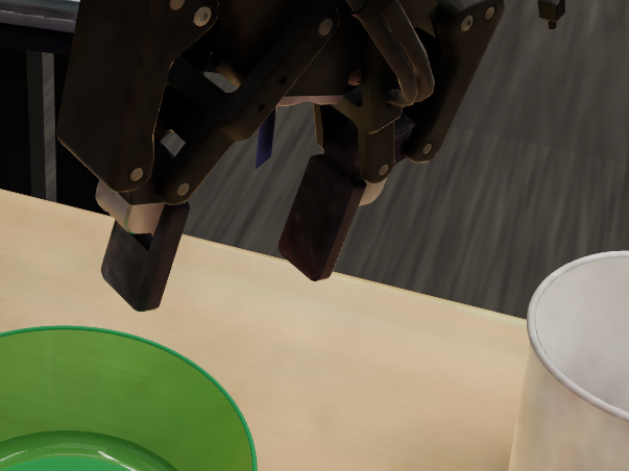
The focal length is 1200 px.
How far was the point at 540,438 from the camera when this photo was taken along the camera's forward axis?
37.0 centimetres

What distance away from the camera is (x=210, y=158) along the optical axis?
0.32 meters

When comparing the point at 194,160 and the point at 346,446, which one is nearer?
the point at 194,160

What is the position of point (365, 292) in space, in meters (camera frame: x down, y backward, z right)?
(0.024, -0.507, 0.021)

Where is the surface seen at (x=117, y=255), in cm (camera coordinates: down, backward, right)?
(0.6, -34.5, -5.7)

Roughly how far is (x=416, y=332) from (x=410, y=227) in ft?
5.82

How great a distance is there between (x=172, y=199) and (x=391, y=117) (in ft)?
0.25

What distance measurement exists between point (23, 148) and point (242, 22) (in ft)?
2.53

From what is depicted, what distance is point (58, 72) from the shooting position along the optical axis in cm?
145.4

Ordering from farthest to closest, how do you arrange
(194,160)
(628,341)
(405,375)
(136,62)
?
(405,375) > (628,341) > (194,160) > (136,62)

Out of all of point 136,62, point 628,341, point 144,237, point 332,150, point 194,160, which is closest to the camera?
point 136,62

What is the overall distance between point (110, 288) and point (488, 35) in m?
0.20

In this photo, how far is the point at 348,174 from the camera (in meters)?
0.38

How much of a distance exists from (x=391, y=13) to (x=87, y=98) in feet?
0.26

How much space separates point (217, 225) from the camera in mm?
2206

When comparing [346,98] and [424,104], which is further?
[424,104]

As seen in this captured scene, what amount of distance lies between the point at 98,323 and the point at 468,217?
1.87 metres

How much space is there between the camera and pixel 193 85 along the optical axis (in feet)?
1.06

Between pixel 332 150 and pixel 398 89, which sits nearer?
pixel 398 89

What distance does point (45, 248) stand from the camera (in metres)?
0.51

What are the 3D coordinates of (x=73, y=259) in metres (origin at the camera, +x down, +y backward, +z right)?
(0.010, -0.502, -0.102)

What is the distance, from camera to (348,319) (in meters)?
0.49

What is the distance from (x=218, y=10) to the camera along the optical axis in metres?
0.29
